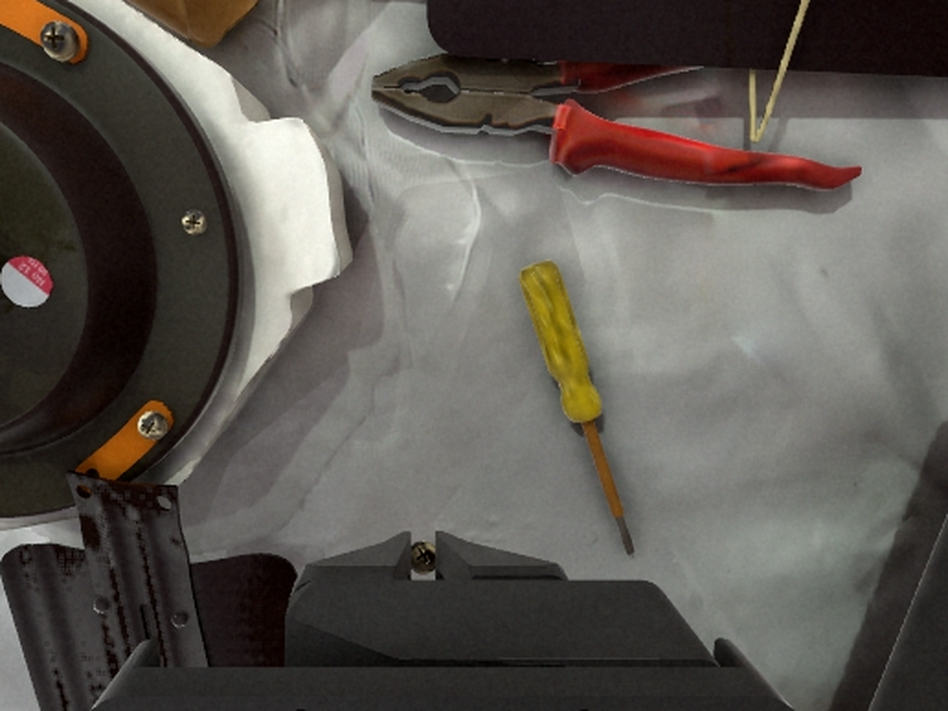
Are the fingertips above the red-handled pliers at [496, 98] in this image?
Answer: No.
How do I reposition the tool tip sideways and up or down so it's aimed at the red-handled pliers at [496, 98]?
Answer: Pointing the fingers straight at the red-handled pliers at [496, 98] calls for a shift of 3.1 cm to the right and 15.8 cm up.
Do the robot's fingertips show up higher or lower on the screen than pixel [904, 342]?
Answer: In the frame, the robot's fingertips appear lower than pixel [904, 342].
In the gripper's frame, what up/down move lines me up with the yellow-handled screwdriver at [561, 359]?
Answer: The up/down move of the end effector in its own frame that lines it up with the yellow-handled screwdriver at [561, 359] is 5.1 cm up.
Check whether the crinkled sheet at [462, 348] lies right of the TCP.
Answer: yes
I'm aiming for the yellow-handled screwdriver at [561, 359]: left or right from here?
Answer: To bring the tool in line with the yellow-handled screwdriver at [561, 359], nudge it right.
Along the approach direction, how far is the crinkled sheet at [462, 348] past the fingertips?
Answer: The remaining forward travel before the fingers are even with the crinkled sheet at [462, 348] is 7.7 cm.
